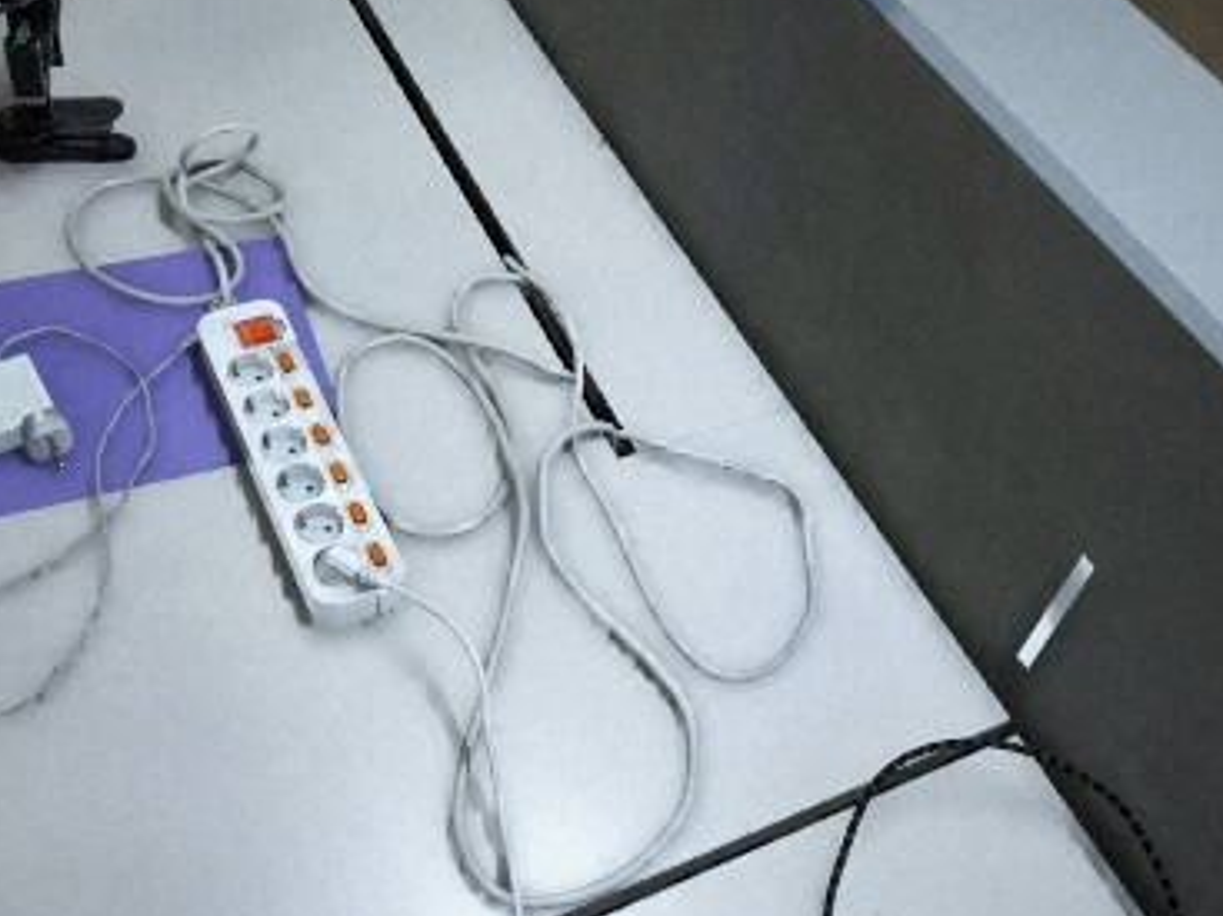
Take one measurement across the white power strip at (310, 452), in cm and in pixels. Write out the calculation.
Actual size ≈ 7.7 cm
Endpoints: (253, 477), (343, 438)
Apparent size = sqrt((343 - 253)^2 + (477 - 438)^2) = 98 px
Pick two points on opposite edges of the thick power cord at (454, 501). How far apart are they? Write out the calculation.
Actual size ≈ 10.8 cm
Endpoints: (400, 529), (519, 469)
Apparent size = sqrt((519 - 400)^2 + (529 - 469)^2) = 133 px
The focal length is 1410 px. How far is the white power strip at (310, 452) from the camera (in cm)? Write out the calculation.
Distance = focal length * actual size / apparent size = 1410 * 7.7 / 98 = 110.8 cm
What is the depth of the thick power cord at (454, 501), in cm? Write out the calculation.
Distance = focal length * actual size / apparent size = 1410 * 10.8 / 133 = 114.5 cm
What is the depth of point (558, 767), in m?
1.01
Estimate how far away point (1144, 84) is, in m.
1.72
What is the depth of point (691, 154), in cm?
134.1
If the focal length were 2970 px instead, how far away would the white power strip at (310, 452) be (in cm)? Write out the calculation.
Distance = focal length * actual size / apparent size = 2970 * 7.7 / 98 = 233.4 cm
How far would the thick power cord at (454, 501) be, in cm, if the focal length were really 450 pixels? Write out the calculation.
Distance = focal length * actual size / apparent size = 450 * 10.8 / 133 = 36.5 cm
